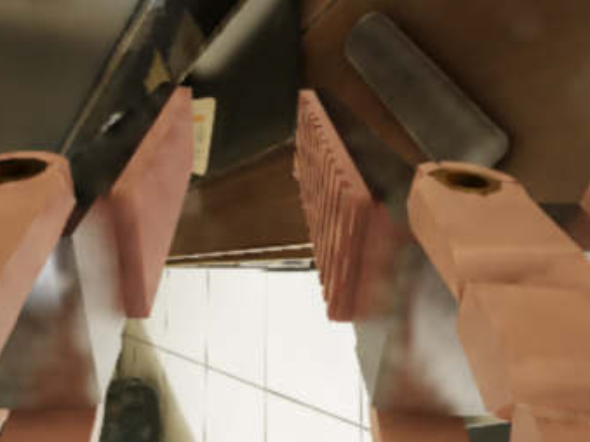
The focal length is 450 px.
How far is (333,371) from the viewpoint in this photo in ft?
4.297

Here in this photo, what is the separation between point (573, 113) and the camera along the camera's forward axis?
0.223 metres

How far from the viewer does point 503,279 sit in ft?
0.107

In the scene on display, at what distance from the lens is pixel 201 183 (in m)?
0.502

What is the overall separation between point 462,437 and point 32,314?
47 millimetres

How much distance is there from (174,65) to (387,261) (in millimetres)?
461

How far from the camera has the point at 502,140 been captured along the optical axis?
239mm

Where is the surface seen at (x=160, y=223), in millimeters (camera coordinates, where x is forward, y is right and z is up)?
(67, -21, 0)

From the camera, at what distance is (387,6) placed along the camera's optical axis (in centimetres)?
31.4

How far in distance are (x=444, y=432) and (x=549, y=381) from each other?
33 mm

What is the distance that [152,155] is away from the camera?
0.200 ft

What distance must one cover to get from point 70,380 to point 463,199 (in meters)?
0.043

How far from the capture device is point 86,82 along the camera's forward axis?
18.24 inches

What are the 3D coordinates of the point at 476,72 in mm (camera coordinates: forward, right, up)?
(261, 99, 84)
